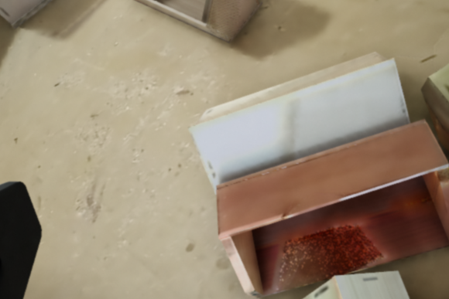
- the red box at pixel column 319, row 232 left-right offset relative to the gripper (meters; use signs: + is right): +0.03
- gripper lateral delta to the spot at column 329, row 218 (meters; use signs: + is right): +0.04
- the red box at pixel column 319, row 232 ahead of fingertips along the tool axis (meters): 0.13
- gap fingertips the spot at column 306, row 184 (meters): 0.15
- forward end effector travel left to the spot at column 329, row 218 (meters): 0.14
